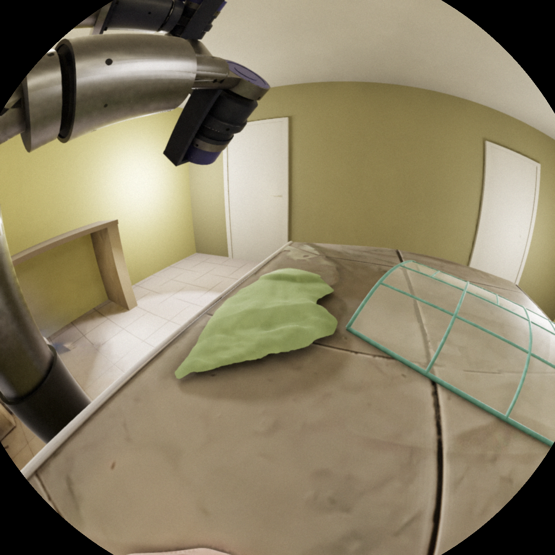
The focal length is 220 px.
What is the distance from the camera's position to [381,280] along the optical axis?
0.803ft

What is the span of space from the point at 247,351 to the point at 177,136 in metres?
0.26

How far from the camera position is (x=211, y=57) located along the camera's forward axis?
0.411ft

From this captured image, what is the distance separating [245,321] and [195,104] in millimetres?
247

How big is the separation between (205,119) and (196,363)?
265 mm

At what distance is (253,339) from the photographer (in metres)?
0.19

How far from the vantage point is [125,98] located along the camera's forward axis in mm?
78

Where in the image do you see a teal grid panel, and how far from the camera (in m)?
(433, 321), 0.182 m

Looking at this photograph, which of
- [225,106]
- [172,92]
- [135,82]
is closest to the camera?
[135,82]

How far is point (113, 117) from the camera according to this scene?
0.282 ft

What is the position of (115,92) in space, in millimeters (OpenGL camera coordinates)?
(-91, 103, -69)

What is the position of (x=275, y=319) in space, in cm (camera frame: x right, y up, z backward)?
(-0.2, -4.2, -21.9)

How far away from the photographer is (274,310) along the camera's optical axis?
0.752ft

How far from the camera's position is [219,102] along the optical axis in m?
0.19

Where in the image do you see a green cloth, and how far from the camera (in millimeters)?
[288, 321], 218 millimeters

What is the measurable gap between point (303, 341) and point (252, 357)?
4.8cm

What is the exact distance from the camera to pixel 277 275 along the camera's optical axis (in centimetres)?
31.7

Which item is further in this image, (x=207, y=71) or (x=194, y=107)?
(x=194, y=107)

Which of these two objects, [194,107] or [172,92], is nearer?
[172,92]
